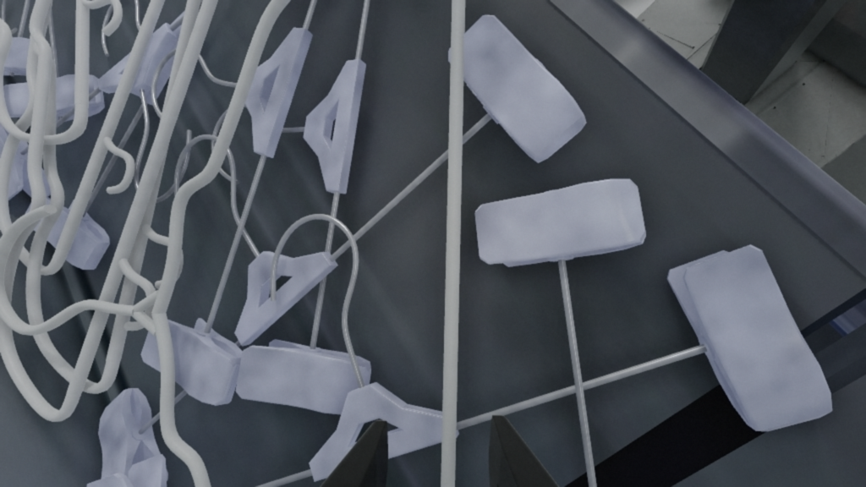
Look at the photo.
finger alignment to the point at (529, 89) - Right: 1.1 inches, then up: 3.2 inches.
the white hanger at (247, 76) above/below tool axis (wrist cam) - Up: 3.4 inches.
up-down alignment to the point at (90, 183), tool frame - Up: 1.3 inches.
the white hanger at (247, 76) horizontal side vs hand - Left.
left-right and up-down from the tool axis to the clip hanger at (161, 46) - Left: 6.1 inches, then up: 4.0 inches.
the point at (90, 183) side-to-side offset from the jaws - Left: 7.4 inches.
